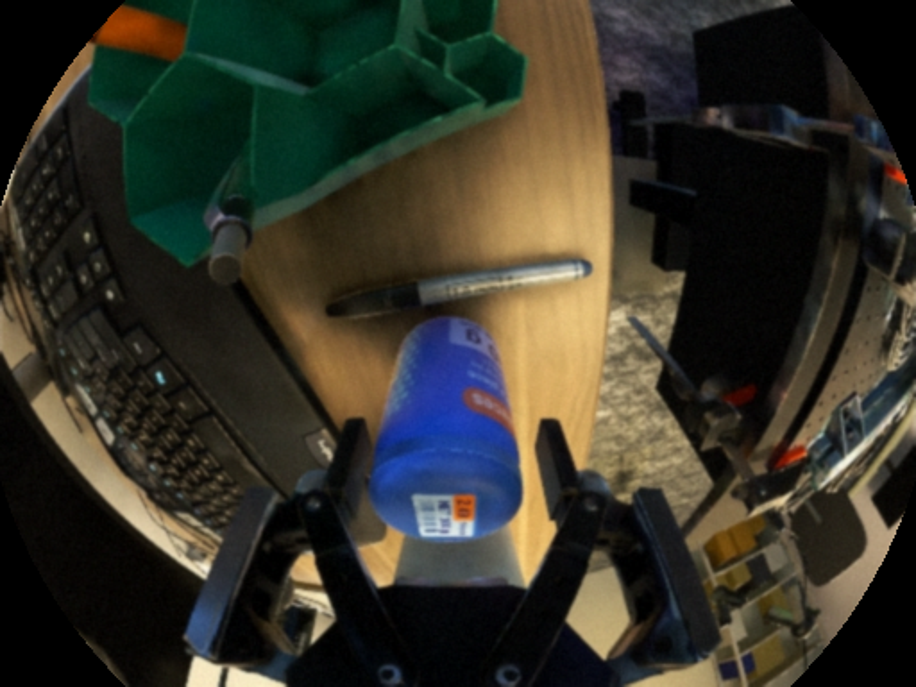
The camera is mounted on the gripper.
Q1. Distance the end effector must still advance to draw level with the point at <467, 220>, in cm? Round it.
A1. 5 cm

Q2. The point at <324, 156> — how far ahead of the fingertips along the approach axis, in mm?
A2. 10 mm

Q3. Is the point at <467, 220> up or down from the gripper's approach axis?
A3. Up

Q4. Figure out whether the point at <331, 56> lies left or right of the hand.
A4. Left

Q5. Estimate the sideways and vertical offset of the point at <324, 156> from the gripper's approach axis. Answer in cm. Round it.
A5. Left by 4 cm; up by 11 cm

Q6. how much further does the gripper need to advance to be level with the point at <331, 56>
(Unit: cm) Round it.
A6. 5 cm

